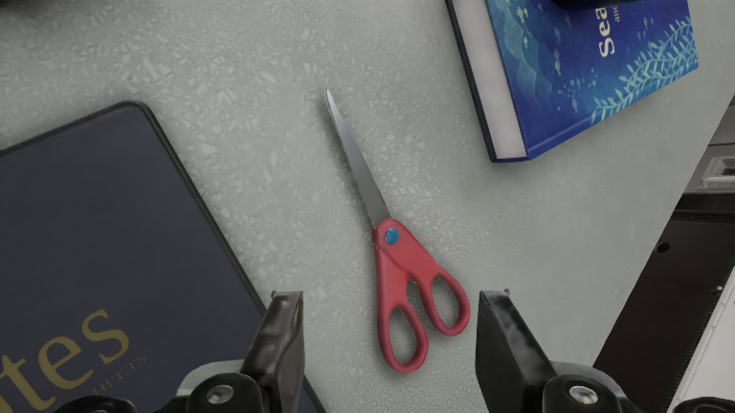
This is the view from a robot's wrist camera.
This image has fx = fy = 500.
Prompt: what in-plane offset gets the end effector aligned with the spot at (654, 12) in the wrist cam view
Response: 0.220 metres right / 0.105 metres up

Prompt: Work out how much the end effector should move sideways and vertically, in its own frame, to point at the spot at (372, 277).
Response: 0.003 metres left / 0.058 metres down

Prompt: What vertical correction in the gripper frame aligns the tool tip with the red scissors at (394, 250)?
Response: 0.041 metres down

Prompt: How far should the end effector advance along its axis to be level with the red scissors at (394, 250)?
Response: 0.162 metres

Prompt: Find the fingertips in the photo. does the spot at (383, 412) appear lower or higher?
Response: lower

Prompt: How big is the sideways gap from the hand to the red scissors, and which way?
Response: 0.010 metres right

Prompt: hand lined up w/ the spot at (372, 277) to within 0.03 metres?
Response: no

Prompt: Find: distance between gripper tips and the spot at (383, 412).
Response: 0.200 metres

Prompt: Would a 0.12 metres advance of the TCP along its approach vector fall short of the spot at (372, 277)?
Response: yes

